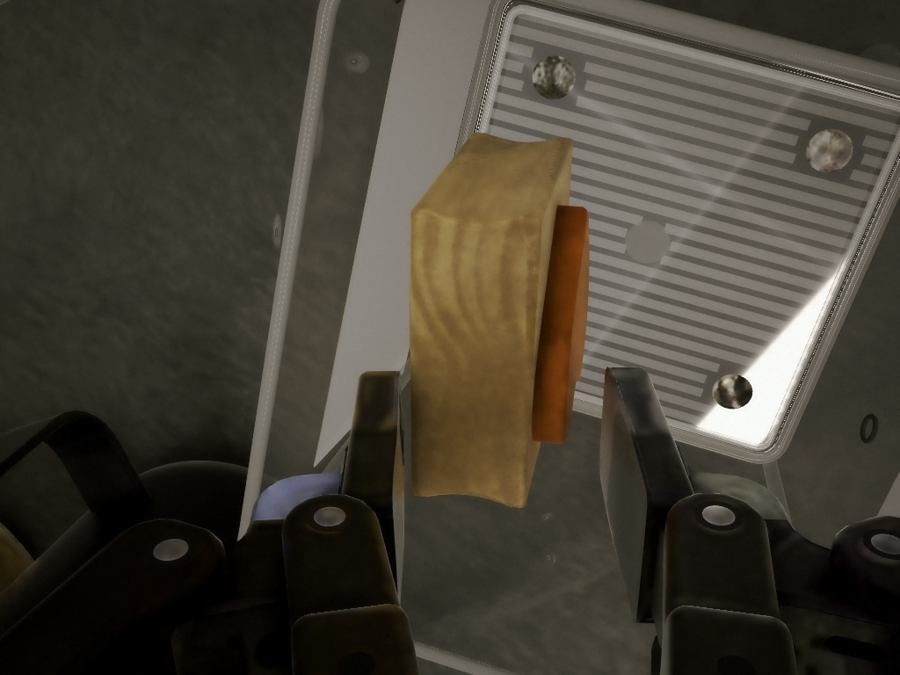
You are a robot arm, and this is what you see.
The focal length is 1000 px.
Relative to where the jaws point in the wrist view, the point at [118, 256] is 0.3 cm up.
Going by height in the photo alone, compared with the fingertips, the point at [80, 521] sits lower.
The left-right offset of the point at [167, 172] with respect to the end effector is 7.0 cm left.
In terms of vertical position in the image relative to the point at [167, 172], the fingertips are further down.
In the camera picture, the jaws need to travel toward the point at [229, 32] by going up.
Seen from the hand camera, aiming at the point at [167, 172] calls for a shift up.
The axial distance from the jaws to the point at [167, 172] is 6.4 cm.
